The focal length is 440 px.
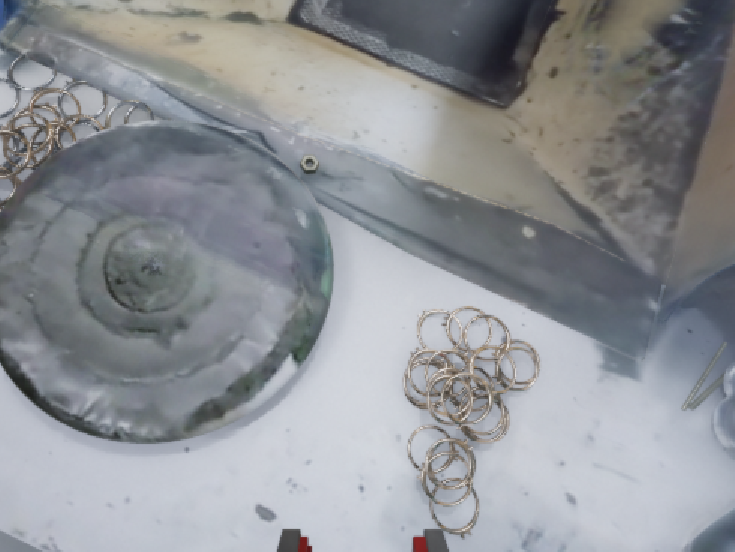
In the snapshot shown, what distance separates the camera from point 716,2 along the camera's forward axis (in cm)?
25.4

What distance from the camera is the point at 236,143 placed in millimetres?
178

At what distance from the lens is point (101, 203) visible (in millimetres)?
166

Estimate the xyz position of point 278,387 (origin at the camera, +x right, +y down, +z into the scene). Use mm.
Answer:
(-34, 42, 162)

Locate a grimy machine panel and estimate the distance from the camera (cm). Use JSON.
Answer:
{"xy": [638, 153], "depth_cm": 23.1}

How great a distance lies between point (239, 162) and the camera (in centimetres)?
17.5

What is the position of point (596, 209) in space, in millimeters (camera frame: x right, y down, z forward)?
(114, -33, 226)

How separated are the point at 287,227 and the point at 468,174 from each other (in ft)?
0.311

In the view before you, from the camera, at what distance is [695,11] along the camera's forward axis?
25.5 cm

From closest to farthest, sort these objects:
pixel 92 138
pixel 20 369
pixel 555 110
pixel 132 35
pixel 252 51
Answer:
pixel 20 369, pixel 92 138, pixel 132 35, pixel 252 51, pixel 555 110

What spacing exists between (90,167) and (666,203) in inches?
10.10

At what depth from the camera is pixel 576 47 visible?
0.268m

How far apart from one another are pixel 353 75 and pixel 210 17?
0.276 feet

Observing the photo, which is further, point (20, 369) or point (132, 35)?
point (132, 35)

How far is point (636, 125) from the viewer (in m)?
0.238

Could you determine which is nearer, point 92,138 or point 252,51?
point 92,138

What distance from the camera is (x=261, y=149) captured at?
0.590 ft

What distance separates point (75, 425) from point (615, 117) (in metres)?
0.287
